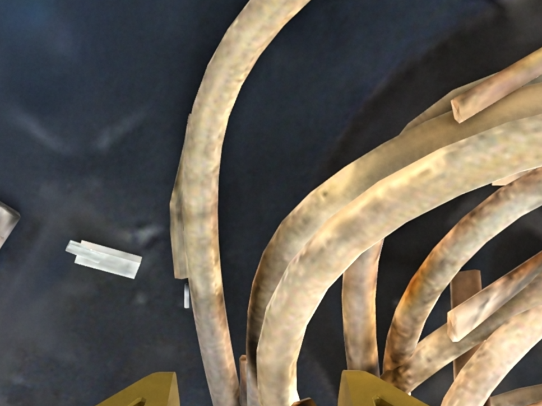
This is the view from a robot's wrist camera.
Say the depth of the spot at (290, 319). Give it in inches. 4.2 inches.
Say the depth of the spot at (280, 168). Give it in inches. 6.0 inches.
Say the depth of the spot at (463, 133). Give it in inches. 4.3 inches.
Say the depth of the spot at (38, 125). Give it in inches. 5.8 inches.
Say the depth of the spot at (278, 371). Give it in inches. 4.5 inches.
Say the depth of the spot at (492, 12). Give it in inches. 5.3 inches.
